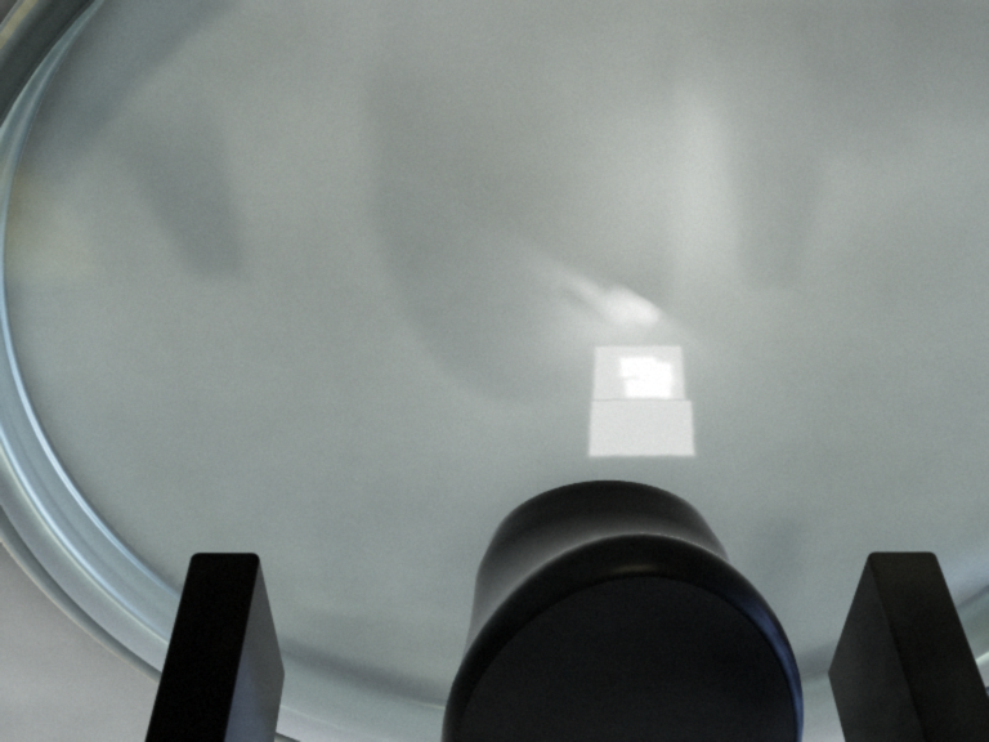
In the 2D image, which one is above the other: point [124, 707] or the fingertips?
the fingertips
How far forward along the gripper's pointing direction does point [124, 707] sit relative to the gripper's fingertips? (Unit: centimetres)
3.6 cm
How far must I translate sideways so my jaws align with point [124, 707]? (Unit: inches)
left 3.0 in
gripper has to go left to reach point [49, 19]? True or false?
true
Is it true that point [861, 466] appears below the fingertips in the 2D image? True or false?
false
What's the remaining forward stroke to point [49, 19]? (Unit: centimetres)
2.5 cm
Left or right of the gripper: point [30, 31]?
left
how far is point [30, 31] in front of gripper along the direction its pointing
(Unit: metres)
0.025 m
